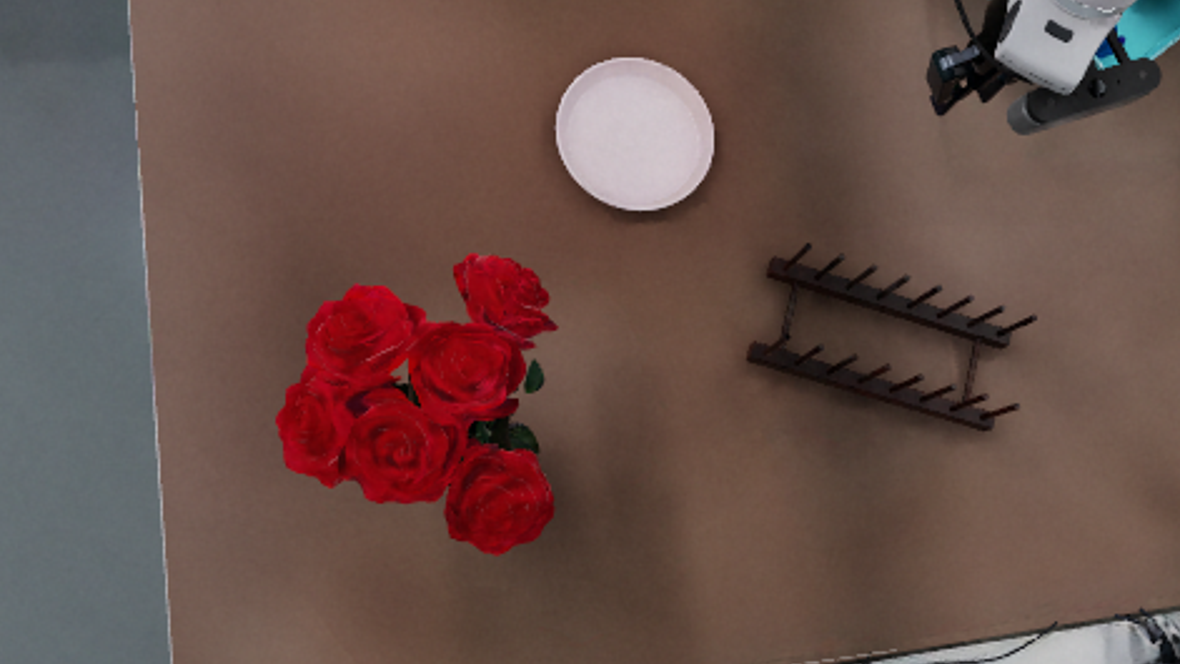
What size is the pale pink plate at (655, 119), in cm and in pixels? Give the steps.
Physical size ≈ 18.2 cm
Edge pixels: (556, 134), (713, 134)
Apparent size = 713 - 556 = 157 px
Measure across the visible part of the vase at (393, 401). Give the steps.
Physical size ≈ 18.5 cm
Edge pixels: (286, 399), (518, 405)
Apparent size = √((518 - 286)² + (405 - 399)²) = 232 px
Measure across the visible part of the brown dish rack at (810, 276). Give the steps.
Physical size ≈ 12.6 cm
Edge pixels: (875, 398), (904, 298)
Apparent size = √((904 - 875)² + (398 - 298)²) = 104 px
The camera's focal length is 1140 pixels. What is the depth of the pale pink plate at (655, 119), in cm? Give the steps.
Distance from the camera = focal length × physical size / apparent size = 1140 × 18.2 / 157 = 132.2 cm
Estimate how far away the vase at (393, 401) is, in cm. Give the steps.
Distance from the camera = focal length × physical size / apparent size = 1140 × 18.5 / 232 = 90.9 cm
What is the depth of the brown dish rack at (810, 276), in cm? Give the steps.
Distance from the camera = focal length × physical size / apparent size = 1140 × 12.6 / 104 = 138.1 cm
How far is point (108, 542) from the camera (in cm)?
181.2
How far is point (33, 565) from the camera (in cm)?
178.4
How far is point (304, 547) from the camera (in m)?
1.185
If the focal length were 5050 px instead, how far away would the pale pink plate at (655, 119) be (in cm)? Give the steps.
Distance from the camera = focal length × physical size / apparent size = 5050 × 18.2 / 157 = 585.4 cm
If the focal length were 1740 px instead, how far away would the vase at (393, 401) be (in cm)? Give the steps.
Distance from the camera = focal length × physical size / apparent size = 1740 × 18.5 / 232 = 138.8 cm
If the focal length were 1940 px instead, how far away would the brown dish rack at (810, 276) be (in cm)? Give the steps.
Distance from the camera = focal length × physical size / apparent size = 1940 × 12.6 / 104 = 235.0 cm
